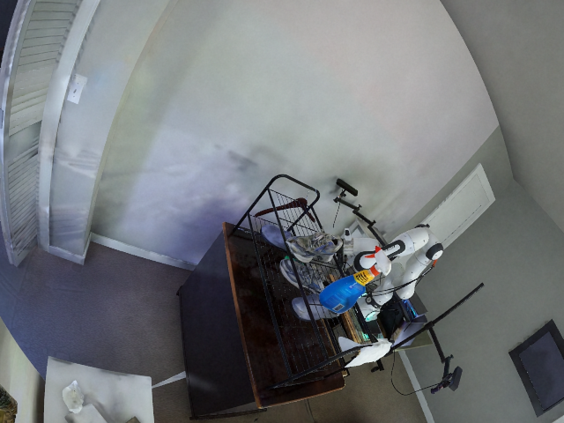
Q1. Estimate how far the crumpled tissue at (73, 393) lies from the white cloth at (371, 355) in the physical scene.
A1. around 88.3 cm

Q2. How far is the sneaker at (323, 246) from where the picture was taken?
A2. around 95.0 cm

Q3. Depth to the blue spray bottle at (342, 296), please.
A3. around 81.0 cm

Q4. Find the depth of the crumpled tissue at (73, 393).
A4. around 42.9 cm

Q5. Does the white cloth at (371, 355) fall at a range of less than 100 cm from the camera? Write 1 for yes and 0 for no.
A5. 1

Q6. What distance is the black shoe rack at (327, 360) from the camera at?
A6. around 64.7 cm

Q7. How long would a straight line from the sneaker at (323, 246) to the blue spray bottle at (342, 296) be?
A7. around 21.0 cm

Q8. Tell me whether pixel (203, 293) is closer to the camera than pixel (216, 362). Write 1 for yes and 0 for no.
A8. 0

